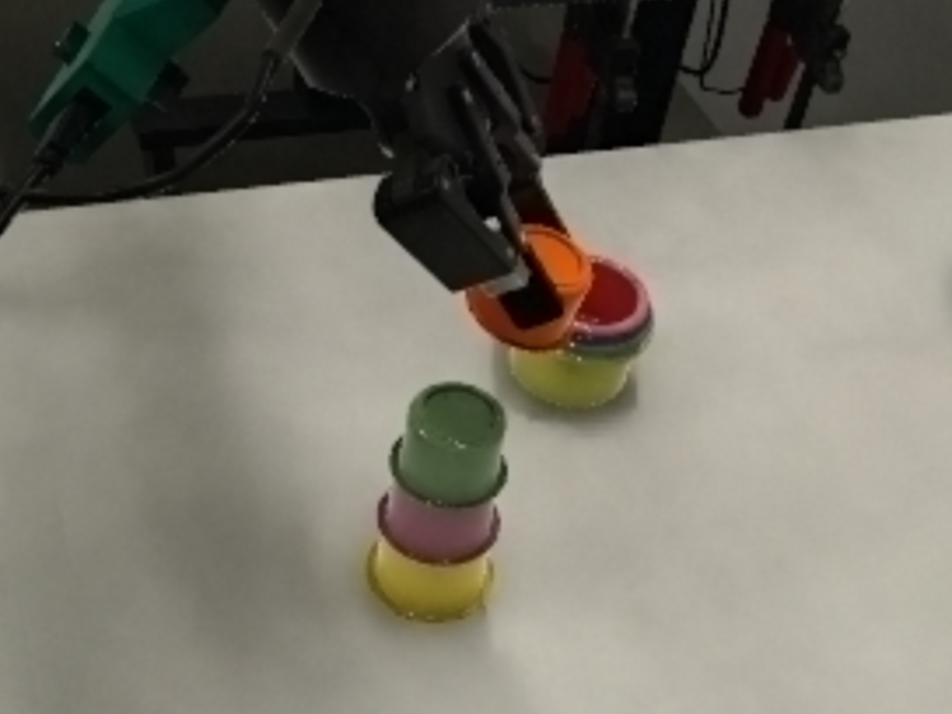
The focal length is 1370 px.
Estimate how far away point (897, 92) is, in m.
1.779
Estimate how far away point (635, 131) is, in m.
1.134
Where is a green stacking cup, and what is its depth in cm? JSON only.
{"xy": [463, 456], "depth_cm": 60.3}
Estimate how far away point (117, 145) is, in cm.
187.2
